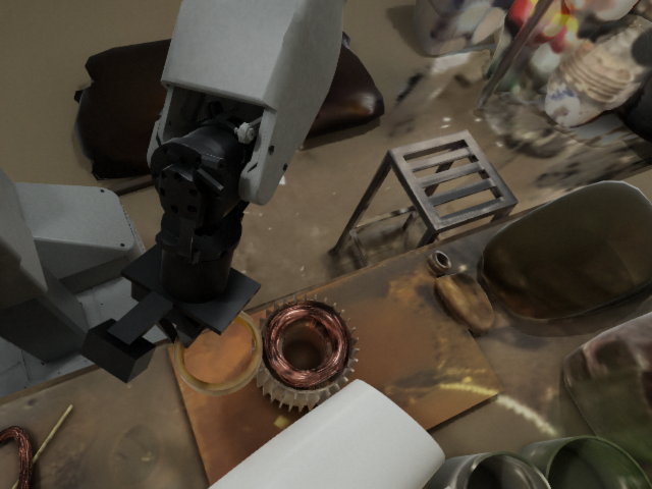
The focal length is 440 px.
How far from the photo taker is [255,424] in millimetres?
554

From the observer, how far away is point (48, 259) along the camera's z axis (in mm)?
1030

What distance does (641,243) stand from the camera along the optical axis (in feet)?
2.324

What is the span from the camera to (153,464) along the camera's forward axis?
20.81 inches

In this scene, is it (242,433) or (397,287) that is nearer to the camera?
(242,433)

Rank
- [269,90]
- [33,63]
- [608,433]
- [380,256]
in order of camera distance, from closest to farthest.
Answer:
[269,90] < [608,433] < [380,256] < [33,63]

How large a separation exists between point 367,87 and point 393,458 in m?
1.685

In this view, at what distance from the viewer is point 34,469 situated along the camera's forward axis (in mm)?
510

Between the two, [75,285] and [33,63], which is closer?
[75,285]

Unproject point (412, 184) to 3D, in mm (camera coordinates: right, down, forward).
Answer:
(211, -146, 1080)

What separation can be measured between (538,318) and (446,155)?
583 millimetres

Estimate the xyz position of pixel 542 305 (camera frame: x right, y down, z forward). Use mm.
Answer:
(324, 91, 660)

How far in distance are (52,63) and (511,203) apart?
6.282ft

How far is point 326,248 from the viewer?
1.640 m

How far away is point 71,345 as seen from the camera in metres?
1.064

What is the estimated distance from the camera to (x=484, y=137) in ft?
6.687

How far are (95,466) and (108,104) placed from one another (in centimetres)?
146.7
